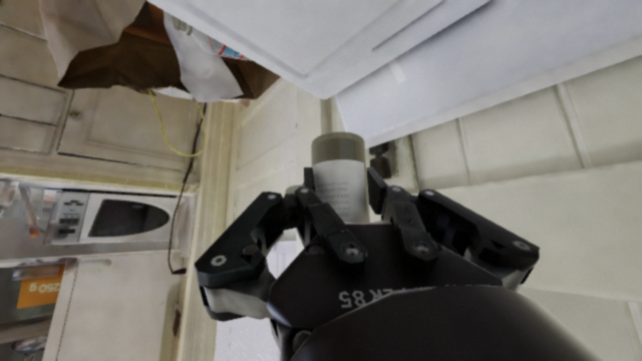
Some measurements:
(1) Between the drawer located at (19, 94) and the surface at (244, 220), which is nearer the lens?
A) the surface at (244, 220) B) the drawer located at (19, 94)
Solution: A
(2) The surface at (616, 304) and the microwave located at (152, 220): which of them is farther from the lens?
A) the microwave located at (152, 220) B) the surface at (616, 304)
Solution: A
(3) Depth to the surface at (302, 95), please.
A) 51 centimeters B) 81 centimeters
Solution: A
